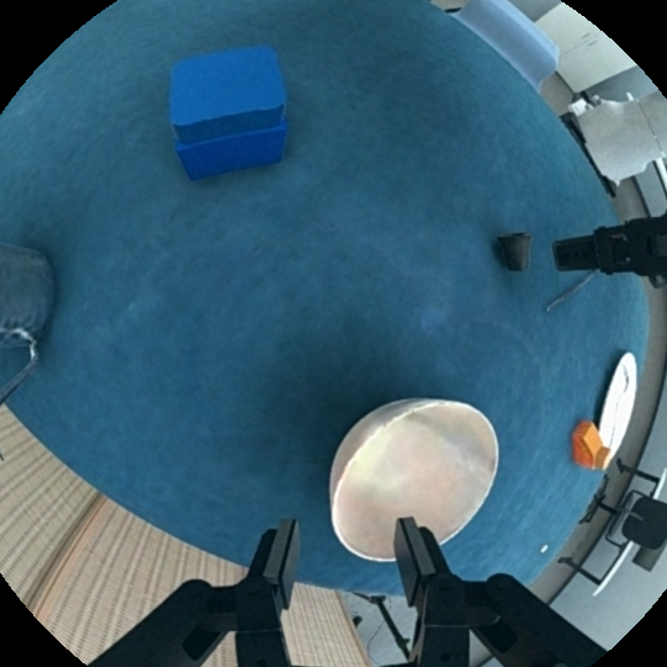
Quick one: depth of the bowl at (440,486)? (Unit: m)
Answer:
0.187 meters.
If you measured straight from the silver metal pitcher at (31,306) to the orange block at (585,432) with a ruler, what would you get? (Unit: m)
Answer:
0.569 meters.
What's the range from the camera to the small black container at (512,252)? (Unit: m)
Answer:
0.194 meters.
Of the two, the blue block at (250,99) and the orange block at (585,432), which one is farther back?
Answer:
The orange block.
Which of the silver metal pitcher at (31,306) or the surface at (503,402) is the shorter distance from the camera?
Answer:
The silver metal pitcher at (31,306).
The black tripod at (381,599): less than 0.3 meters from camera? True or false?
Answer:
False.
